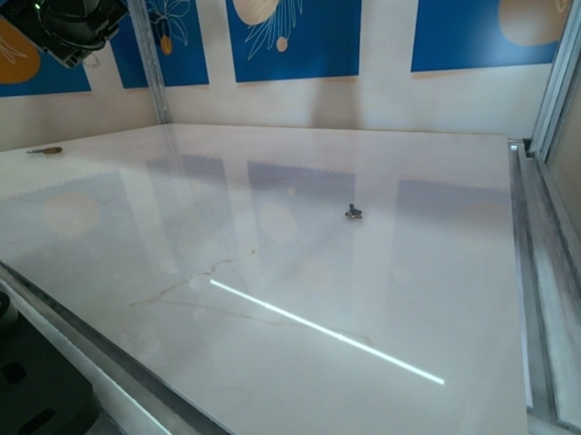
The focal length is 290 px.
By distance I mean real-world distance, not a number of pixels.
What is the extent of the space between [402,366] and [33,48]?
1.188 meters

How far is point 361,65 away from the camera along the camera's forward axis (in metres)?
0.715

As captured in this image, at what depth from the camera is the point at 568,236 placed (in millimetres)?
295

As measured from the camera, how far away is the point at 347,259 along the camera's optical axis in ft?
0.730

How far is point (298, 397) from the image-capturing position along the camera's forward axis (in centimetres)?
12.7

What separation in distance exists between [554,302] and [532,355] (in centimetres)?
4.4

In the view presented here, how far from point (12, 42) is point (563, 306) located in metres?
1.250

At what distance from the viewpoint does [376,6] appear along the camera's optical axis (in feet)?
2.134

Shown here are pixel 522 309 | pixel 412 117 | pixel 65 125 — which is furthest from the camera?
pixel 65 125

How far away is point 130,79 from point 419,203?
1.154 meters

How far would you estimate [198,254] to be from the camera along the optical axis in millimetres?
244

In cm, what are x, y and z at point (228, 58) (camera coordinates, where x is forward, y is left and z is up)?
(92.6, 19.6, 50.4)

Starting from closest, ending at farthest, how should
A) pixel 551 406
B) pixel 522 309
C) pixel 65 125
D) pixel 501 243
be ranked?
pixel 551 406, pixel 522 309, pixel 501 243, pixel 65 125

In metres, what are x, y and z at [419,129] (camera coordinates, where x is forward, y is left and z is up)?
(0.698, -0.314, 0.213)

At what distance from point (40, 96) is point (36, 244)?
858 millimetres

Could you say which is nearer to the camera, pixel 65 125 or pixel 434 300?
pixel 434 300

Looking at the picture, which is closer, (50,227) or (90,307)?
(90,307)

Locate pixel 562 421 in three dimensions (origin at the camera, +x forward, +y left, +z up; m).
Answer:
(0.116, -0.113, -0.085)

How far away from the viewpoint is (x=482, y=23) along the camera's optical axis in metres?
0.564

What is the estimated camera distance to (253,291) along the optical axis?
0.639 feet

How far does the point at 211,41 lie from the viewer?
0.935 metres

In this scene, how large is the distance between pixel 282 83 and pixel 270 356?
0.846 metres

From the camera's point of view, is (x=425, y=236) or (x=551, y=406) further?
(x=425, y=236)
